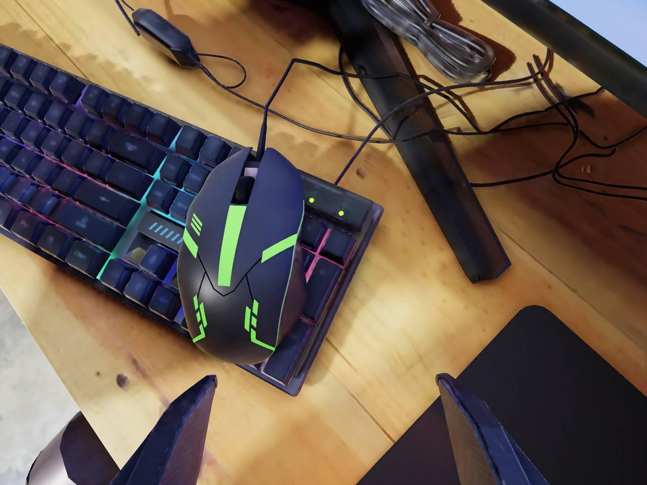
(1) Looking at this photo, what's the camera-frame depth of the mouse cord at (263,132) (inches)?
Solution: Approx. 7.9 in.
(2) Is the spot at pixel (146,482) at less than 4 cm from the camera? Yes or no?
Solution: No.
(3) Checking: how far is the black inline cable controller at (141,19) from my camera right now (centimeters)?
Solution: Approx. 26.6 cm.
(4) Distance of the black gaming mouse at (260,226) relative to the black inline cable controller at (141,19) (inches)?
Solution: Approx. 8.9 in.
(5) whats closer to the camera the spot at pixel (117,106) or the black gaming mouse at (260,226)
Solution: The black gaming mouse at (260,226).
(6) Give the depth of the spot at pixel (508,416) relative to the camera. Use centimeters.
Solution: Approx. 19.6 cm.
